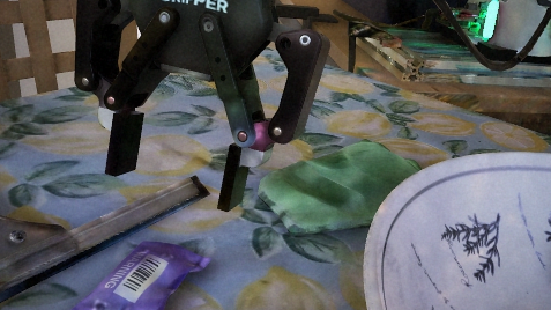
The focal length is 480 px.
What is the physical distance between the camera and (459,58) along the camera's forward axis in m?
0.81

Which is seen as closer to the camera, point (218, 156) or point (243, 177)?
point (243, 177)

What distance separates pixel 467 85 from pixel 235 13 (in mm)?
658

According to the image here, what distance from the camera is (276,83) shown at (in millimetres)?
626

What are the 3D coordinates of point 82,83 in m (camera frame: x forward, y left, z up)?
(0.274, 0.109, 0.040)

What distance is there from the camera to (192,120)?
495 mm

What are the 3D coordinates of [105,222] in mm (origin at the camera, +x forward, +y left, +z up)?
(316, 110, -44)

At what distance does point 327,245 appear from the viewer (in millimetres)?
333

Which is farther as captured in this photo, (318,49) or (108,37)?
(108,37)

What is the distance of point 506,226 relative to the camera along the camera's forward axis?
0.32m

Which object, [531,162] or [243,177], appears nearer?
[243,177]

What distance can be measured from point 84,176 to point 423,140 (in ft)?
1.10

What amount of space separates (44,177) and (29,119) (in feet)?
0.37

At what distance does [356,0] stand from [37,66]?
927 mm

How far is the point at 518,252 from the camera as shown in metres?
0.31

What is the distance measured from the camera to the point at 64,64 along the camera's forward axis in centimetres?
62.8

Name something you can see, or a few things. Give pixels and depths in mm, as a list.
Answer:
- green cloth [310, 207]: 354 mm
- purple snack packet [135, 288]: 261 mm

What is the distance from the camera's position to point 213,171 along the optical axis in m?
0.41
